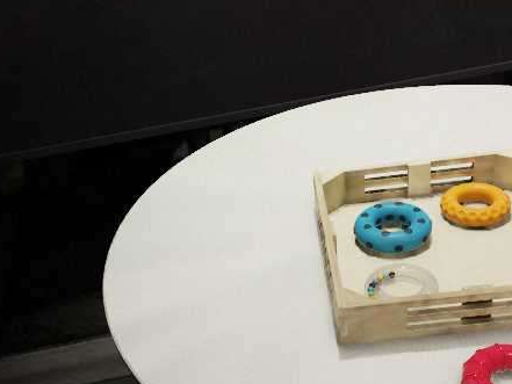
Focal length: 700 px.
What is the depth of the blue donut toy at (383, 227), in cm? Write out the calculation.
Actual size: about 9.7 cm
Edges: (352, 227), (431, 227)
Size in pixels = 431 - 352 = 79 px
Distance from the camera = focal length * actual size / size in pixels = 700 * 9.7 / 79 = 85.9 cm
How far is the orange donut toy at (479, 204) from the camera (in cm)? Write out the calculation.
Actual size: about 8.6 cm
Edges: (440, 204), (510, 204)
Size in pixels = 510 - 440 = 70 px
Distance from the camera = focal length * actual size / size in pixels = 700 * 8.6 / 70 = 86.0 cm
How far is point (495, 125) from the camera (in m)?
1.12
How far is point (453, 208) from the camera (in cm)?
89.3
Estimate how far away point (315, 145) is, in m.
1.14
